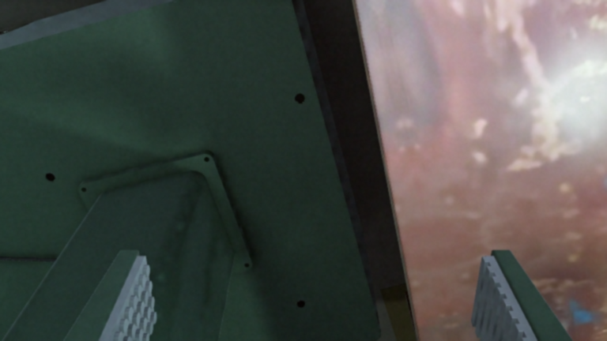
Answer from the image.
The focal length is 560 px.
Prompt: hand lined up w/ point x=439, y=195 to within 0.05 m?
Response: nope

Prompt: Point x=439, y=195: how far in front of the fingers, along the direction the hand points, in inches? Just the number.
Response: 3.4

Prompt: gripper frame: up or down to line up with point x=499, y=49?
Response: up

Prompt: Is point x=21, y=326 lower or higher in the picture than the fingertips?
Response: lower

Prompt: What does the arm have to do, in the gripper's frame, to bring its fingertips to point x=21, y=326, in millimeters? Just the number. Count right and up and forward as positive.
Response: (-248, -244, 243)

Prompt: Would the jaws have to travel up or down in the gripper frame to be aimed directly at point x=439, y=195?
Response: down

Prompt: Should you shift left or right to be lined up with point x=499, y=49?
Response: right

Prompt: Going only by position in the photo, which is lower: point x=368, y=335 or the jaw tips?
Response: point x=368, y=335

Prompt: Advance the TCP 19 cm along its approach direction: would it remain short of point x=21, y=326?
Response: yep

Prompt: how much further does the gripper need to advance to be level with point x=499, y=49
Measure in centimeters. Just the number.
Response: 8.8

